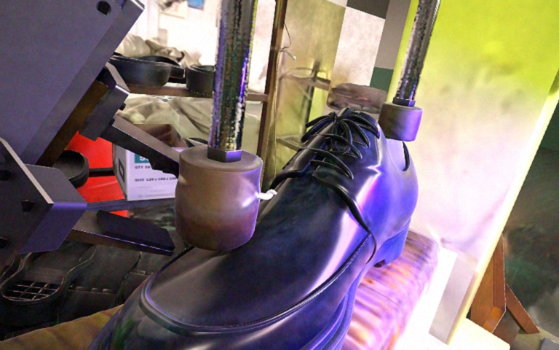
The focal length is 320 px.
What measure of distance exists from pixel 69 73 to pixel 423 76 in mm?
398

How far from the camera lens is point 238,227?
0.514ft

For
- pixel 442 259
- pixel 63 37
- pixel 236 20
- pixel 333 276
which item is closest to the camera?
pixel 63 37

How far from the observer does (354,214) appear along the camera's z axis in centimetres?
18.8

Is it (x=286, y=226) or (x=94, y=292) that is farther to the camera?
(x=94, y=292)

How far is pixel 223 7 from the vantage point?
0.435 ft

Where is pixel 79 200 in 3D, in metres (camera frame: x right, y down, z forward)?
(-0.073, 0.009, 0.119)

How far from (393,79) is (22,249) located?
43.2cm

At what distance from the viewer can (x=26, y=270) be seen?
0.61 meters

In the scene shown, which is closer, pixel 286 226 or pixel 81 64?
pixel 81 64

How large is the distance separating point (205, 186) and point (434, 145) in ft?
1.16

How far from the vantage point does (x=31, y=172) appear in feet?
0.37

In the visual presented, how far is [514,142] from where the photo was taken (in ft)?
1.16

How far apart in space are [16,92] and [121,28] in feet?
0.14

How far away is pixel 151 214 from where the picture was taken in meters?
1.92

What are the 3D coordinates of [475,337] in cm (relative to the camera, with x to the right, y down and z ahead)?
(28.1, 23.2, 46.4)

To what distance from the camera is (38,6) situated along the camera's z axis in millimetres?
103
